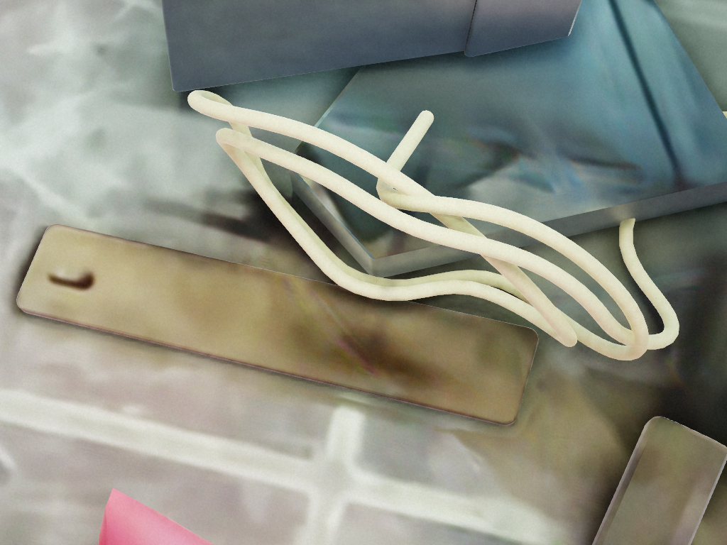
Query: The cream cord at [463, 282] is how far from the camera? Measure in centimetres.
Result: Approximately 36.1 centimetres.
Query: distance from camera to the brown flat bar at [155, 301]? Measure in centimetres.
Result: Approximately 36.7 centimetres.
Query: What distance is the surface at [635, 326] from the camera at? Measure in centimetres.
Result: Approximately 32.2 centimetres.
Query: I'd like to know the distance between the surface at [586, 13] and the brown flat bar at [155, 301]. Measure in centimetres.
Result: Approximately 12.7 centimetres.
